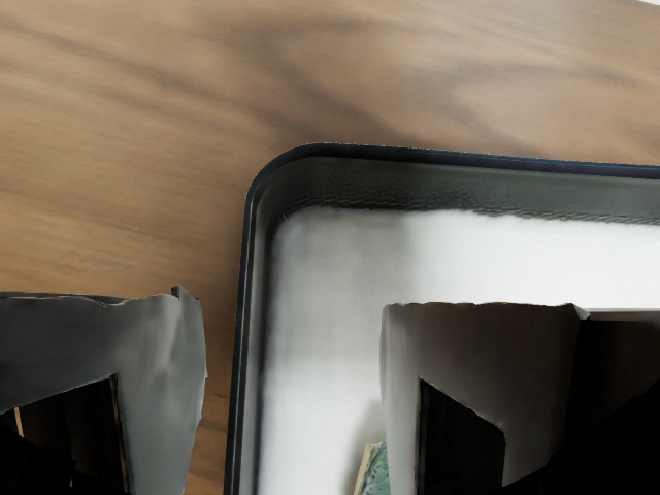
Say how far the surface at [635, 255] is from the surface at [408, 104]. (in m) Answer: 0.108 m
Taking depth into account, what's the distance between the surface at [328, 354] and the surface at [74, 146] (m)? Answer: 0.126 m
What is the distance between the camera and the surface at [408, 104] (m)? Answer: 0.229 m
How far is the surface at [635, 255] from me, looking through this camera (m)? Answer: 0.184 m
How far into the scene is the surface at [308, 422], counting from the camera (m)? Answer: 0.143 m
What distance separates the surface at [74, 146] from the camera (m)? Answer: 0.197 m
